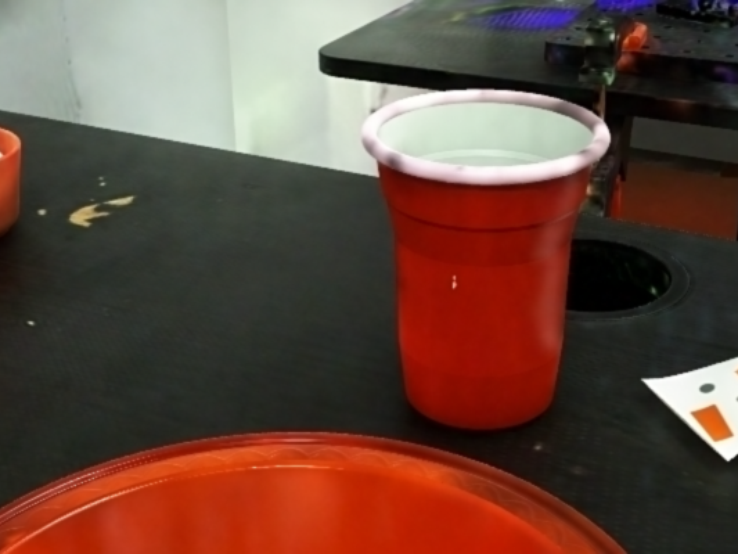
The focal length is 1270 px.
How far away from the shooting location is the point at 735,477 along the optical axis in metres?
0.40

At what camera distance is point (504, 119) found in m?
0.44

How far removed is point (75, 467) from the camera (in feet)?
1.36

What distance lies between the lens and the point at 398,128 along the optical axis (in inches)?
16.94

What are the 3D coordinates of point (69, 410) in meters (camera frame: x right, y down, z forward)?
(-0.105, 0.047, 0.448)

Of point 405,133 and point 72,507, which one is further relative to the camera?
point 405,133

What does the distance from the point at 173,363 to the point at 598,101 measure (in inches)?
13.44

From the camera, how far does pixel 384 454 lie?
0.33 meters

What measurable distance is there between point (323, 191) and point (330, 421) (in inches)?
8.37

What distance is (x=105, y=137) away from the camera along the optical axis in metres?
0.71

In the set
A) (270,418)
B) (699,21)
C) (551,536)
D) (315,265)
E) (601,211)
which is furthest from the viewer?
(699,21)

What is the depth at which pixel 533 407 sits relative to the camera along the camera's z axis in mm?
430

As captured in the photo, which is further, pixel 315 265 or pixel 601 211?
pixel 601 211

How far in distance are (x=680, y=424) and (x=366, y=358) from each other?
119mm

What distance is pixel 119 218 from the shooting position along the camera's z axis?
0.60 m

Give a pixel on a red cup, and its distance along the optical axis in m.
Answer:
(472, 176), 0.373 m

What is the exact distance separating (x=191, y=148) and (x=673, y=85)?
0.28 m

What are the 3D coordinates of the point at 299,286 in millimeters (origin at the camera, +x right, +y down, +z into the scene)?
(-29, 4, 534)
